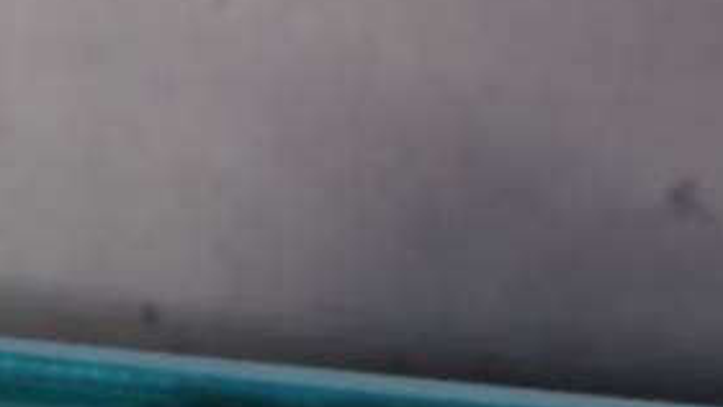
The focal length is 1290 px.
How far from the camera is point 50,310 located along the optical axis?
115 millimetres

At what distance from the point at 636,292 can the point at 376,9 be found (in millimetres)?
34

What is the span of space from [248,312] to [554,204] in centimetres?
2.9

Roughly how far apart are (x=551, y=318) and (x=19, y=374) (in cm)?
4.6

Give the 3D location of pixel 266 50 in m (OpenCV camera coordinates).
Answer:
(-0.008, -0.014, 0.114)

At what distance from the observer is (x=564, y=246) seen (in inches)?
4.50

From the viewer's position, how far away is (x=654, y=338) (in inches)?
4.50

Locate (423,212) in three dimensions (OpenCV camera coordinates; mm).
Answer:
(5, 1, 114)

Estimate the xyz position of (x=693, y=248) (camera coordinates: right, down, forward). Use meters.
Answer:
(0.029, 0.004, 0.114)

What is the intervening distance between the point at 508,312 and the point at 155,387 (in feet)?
0.11

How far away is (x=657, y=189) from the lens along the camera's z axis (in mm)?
114

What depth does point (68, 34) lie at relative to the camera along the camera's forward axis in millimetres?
115

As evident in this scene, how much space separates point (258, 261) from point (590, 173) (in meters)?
0.03

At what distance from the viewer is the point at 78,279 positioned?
0.377ft

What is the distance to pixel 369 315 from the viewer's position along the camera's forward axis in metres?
0.12

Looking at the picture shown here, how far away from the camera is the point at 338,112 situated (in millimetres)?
114

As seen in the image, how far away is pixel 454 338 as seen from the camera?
0.12 metres
